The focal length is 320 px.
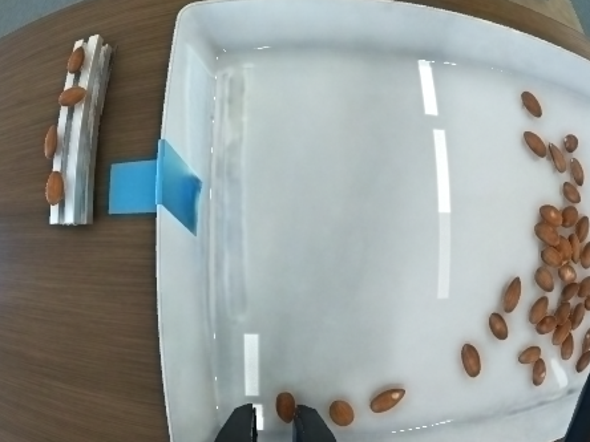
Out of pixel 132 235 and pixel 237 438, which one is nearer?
pixel 237 438

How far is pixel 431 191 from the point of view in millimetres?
164

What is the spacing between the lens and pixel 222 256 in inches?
6.35

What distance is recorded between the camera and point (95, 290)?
0.16 metres

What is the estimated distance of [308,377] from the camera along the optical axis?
157 mm

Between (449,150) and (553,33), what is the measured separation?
0.18 meters

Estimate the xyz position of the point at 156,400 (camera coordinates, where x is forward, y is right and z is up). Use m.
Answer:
(0.158, -0.083, -0.108)

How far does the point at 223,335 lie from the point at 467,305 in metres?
0.14

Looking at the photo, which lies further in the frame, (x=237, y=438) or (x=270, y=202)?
(x=270, y=202)

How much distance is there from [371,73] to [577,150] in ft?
0.54

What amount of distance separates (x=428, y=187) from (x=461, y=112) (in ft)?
0.18

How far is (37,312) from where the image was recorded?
6.35 inches

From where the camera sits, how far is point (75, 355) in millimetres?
160

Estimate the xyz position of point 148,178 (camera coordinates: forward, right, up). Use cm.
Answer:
(16.6, -8.2, 2.5)

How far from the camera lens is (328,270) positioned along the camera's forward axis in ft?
0.53

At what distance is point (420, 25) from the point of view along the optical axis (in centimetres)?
14.9

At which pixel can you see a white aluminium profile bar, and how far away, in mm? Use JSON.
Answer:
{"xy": [89, 120], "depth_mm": 161}

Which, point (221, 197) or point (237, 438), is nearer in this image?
point (237, 438)
